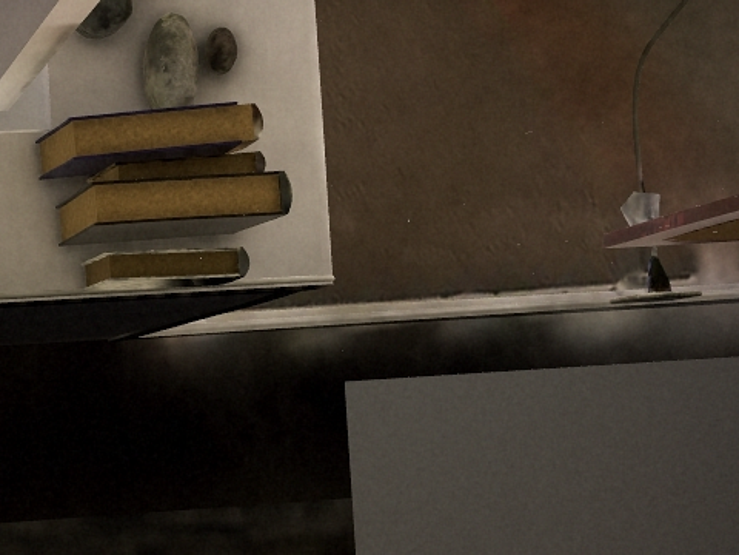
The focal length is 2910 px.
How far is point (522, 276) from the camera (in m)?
3.713
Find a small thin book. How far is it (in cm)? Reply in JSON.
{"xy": [168, 261], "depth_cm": 225.7}
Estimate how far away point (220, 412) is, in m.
3.622
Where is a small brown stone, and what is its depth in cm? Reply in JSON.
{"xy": [214, 56], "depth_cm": 239.4}
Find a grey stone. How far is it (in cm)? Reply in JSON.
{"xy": [174, 57], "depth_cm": 236.3}
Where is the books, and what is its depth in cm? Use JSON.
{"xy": [202, 215], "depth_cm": 219.6}
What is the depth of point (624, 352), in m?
3.735
